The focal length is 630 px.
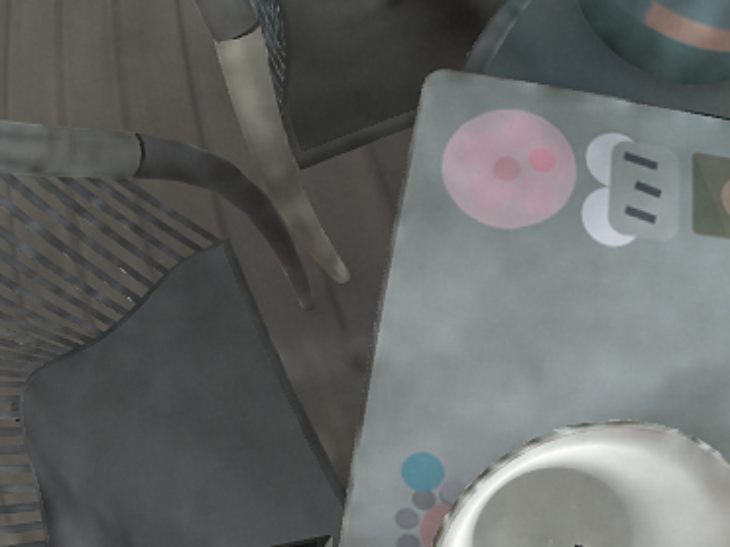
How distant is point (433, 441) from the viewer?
23.9 centimetres

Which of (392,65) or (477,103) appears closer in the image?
(477,103)

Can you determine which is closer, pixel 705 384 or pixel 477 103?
pixel 705 384

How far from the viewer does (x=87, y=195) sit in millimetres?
439

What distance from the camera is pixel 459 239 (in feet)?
0.85

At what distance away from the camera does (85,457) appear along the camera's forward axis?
565 millimetres

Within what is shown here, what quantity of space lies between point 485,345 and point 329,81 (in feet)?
1.52

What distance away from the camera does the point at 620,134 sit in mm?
262

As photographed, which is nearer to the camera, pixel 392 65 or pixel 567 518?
pixel 567 518

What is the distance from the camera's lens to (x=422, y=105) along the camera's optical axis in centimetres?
27.6

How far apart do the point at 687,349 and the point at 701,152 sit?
0.309 feet

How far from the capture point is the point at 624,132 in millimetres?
262

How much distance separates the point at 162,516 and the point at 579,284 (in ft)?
1.55

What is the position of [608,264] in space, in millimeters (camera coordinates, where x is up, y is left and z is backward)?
(2, -101, -248)

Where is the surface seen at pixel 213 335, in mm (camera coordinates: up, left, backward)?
(-61, 144, -585)

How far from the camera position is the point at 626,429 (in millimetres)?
145

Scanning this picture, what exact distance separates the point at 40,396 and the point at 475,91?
1.762 feet

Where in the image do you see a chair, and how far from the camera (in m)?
(144,473), 0.559 m
